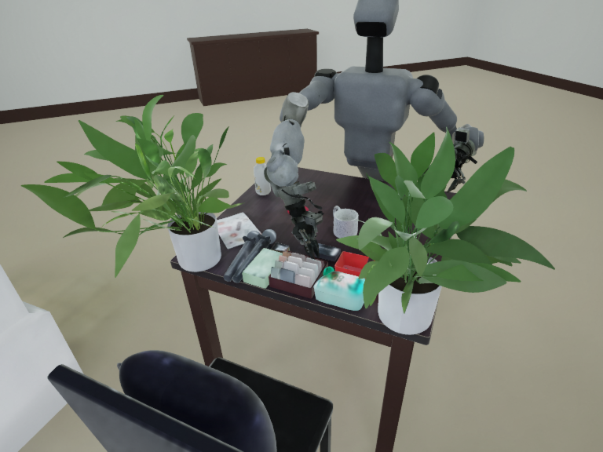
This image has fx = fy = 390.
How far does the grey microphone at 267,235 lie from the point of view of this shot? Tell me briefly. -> Roughly 1379 millimeters from the viewpoint.
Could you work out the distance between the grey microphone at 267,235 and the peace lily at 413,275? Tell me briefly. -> 554 millimeters or so.
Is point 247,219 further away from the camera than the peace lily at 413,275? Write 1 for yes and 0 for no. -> 1
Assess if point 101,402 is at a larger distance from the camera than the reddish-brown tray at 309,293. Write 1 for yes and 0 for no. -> 0
